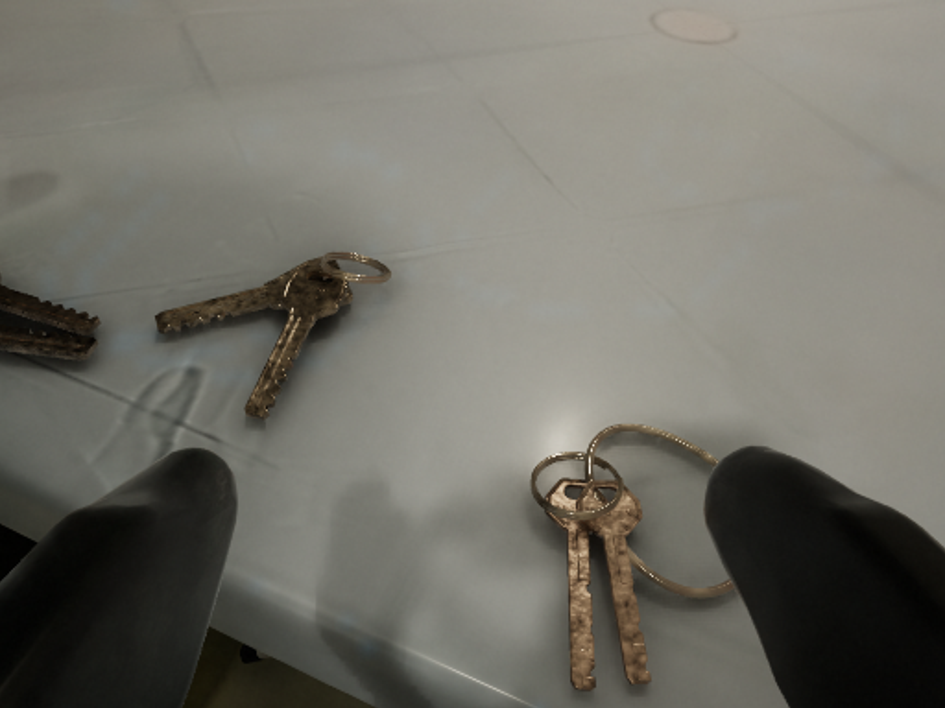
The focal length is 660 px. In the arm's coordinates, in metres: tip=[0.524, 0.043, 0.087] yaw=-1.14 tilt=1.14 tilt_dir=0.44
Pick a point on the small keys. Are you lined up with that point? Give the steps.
Small keys: at (589, 515)
Spot straight below the gripper: (461, 638)
Gap right in the image ~ 0.031 m
Gap up in the image ~ 0.025 m
Image right, in the arm's axes = (cos(yaw), sin(yaw)) = (cos(-1.14), sin(-1.14)) = (0.418, -0.909)
Image up, in the arm's axes = (-sin(yaw), cos(yaw)) = (0.909, 0.418)
Move = gap right * image right + gap up * image up = 0.031 * (0.418, -0.909) + 0.025 * (0.909, 0.418) = (0.036, -0.018) m
New position = tip + move = (0.524, 0.043) + (0.036, -0.018) = (0.560, 0.025) m
Distance to move = sqrt(0.036**2 + (-0.018)**2) = 0.040 m
Lined up (within 0.02 m)? 0.040 >= 0.02, so no
